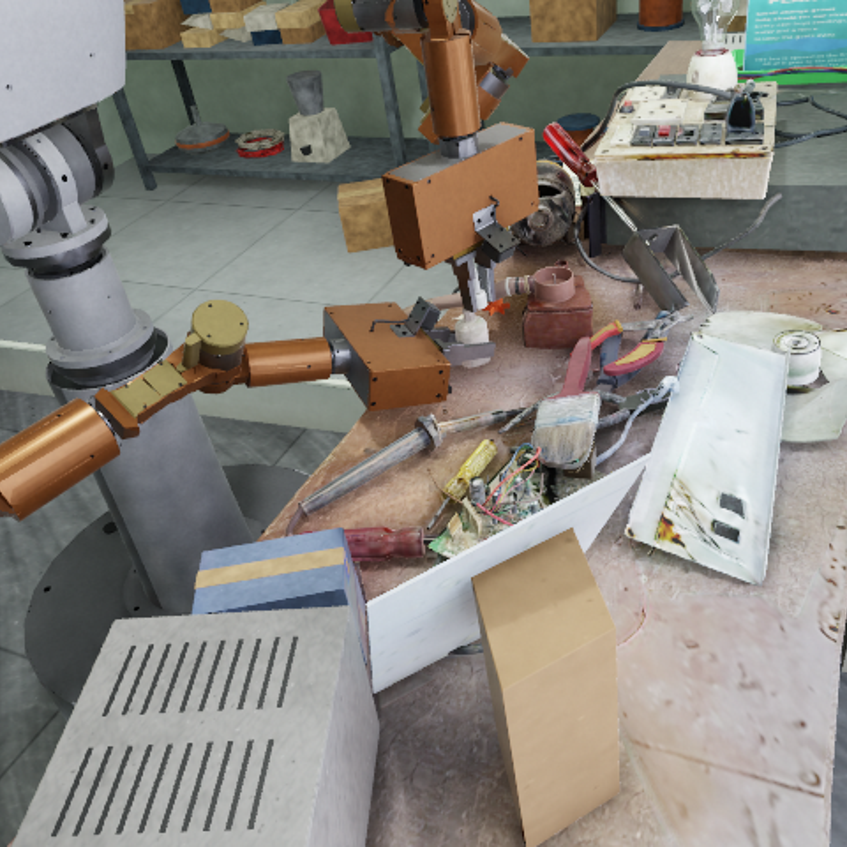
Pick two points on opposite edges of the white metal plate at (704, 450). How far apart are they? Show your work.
Actual size ≈ 10.7 cm
Opposite edges: (651, 448), (777, 465)
Size in pixels = √((777 − 651)² + (465 − 448)²) = 127 px
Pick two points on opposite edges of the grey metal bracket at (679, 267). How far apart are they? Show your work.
Actual size ≈ 7.1 cm
Opposite edges: (647, 291), (698, 254)
Size in pixels = √((698 − 647)² + (291 − 254)²) = 63 px
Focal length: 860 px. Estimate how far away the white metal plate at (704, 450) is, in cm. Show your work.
Distance = focal length × actual size / size in pixels = 860 × 10.7 / 127 = 72.5 cm
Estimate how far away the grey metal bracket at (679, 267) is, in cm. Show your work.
Distance = focal length × actual size / size in pixels = 860 × 7.1 / 63 = 96.9 cm
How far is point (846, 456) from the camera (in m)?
0.760
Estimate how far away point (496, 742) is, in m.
0.574
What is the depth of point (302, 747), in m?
0.443
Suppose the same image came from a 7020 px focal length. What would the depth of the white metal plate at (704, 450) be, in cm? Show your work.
Distance = focal length × actual size / size in pixels = 7020 × 10.7 / 127 = 591.4 cm
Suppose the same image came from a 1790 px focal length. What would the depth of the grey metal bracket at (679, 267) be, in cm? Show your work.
Distance = focal length × actual size / size in pixels = 1790 × 7.1 / 63 = 201.7 cm
